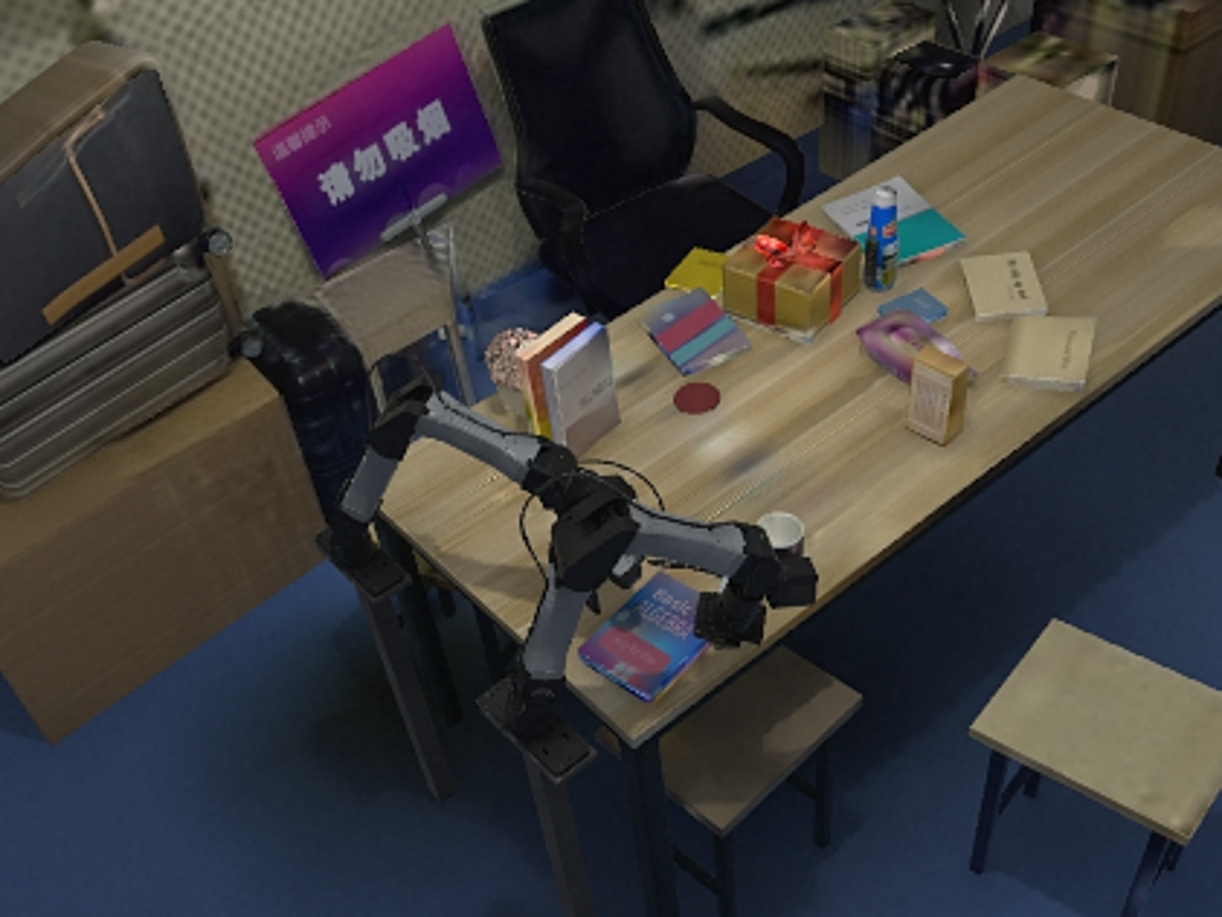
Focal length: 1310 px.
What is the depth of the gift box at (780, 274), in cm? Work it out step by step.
Actual size ≈ 26.3 cm
Edge pixels: (731, 256), (853, 301)
Size in the image = √((853 − 731)² + (301 − 256)²) = 130 px
Distance from the camera = focal length × actual size / size in the image = 1310 × 26.3 / 130 = 265.0 cm
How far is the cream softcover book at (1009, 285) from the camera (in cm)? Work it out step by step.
Actual size ≈ 13.7 cm
Edge pixels: (967, 290), (1038, 282)
Size in the image = √((1038 − 967)² + (290 − 282)²) = 71 px
Distance from the camera = focal length × actual size / size in the image = 1310 × 13.7 / 71 = 252.8 cm
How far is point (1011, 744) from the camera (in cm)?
221.7
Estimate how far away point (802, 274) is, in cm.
250.6
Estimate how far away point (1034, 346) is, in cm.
243.2
